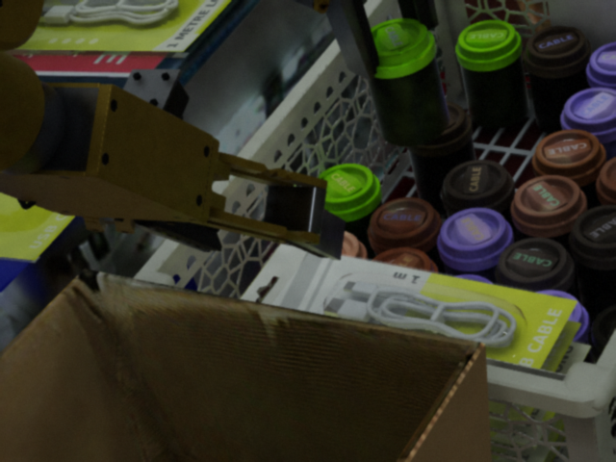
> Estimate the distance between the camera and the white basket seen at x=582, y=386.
The depth of the white basket seen at x=582, y=386 is 895 mm.
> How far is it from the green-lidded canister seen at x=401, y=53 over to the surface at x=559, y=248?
The direct distance between the green-lidded canister seen at x=401, y=53 and the surface at x=559, y=248 works out to 162 mm.
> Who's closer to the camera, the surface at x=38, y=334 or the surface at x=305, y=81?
Measured from the camera, the closer of the surface at x=38, y=334 and the surface at x=305, y=81 is the surface at x=38, y=334.
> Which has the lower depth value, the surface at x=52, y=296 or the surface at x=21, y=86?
Between the surface at x=52, y=296 and the surface at x=21, y=86, the one that comes first in depth is the surface at x=21, y=86.
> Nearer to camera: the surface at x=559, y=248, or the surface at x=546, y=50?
The surface at x=559, y=248 and the surface at x=546, y=50 differ in depth, and the closer of them is the surface at x=559, y=248.
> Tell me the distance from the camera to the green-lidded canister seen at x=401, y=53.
Looking through the camera, the green-lidded canister seen at x=401, y=53 is about 1083 mm away.
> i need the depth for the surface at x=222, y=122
From the lens, the surface at x=222, y=122 is about 1170 mm away.
